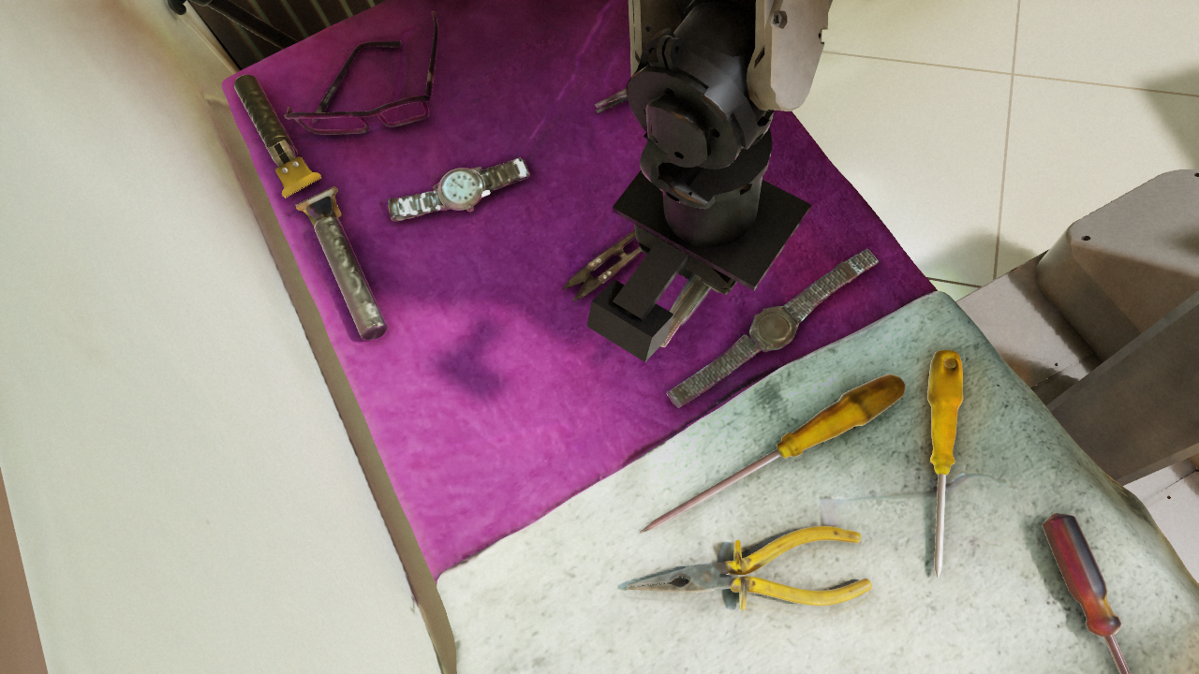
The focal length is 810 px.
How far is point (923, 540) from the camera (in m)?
0.557
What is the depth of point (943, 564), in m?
0.550
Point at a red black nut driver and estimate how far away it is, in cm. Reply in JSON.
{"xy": [1090, 600], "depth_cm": 51.4}
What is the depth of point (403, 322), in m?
0.669
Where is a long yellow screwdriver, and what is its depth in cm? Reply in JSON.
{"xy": [807, 435], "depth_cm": 57.4}
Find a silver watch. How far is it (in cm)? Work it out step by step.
Position in the image: (768, 321)
Edge pixels: (668, 397), (876, 259)
Size in the image = sqrt((876 - 668)^2 + (397 - 259)^2) = 250 px
Physical size: about 20.0 cm
Distance = focal length * physical size / size in the image = 810 * 20.0 / 250 = 64.8 cm
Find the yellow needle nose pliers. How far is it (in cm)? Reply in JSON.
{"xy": [705, 573], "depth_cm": 55.2}
